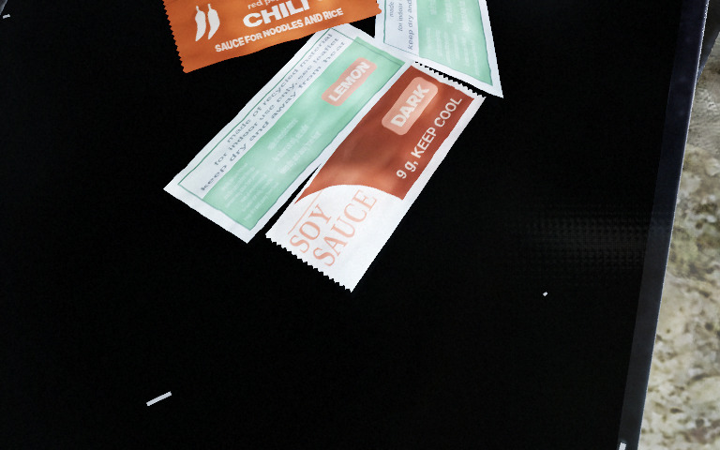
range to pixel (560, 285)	330 millimetres
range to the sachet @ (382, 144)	353 millimetres
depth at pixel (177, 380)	322 millimetres
